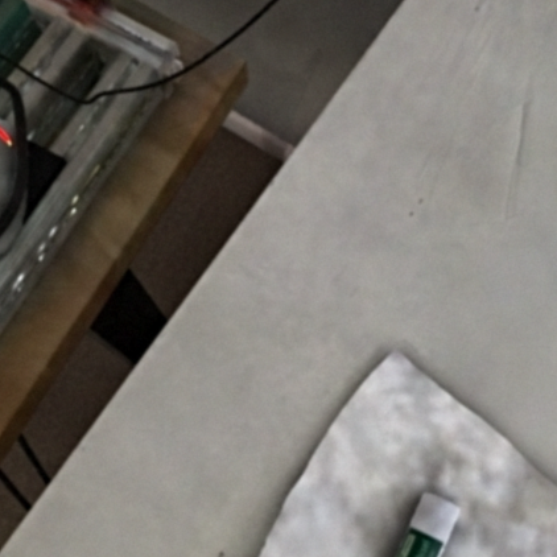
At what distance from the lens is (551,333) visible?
9.10 inches

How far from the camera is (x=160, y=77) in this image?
22.91 inches

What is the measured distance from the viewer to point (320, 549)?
0.177m

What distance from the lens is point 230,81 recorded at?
61.4 cm

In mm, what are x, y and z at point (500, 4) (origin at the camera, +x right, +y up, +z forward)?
(137, 146, 324)

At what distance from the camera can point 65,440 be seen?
1.268 metres

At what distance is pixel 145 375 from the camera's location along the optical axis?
9.21 inches

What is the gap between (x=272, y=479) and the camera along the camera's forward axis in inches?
8.15

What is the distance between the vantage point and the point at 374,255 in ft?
0.840

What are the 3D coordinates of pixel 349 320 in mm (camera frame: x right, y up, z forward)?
(39, -28, 241)

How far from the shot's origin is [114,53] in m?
0.585

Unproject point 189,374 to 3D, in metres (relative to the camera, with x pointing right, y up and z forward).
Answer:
(-0.040, -0.053, 0.233)
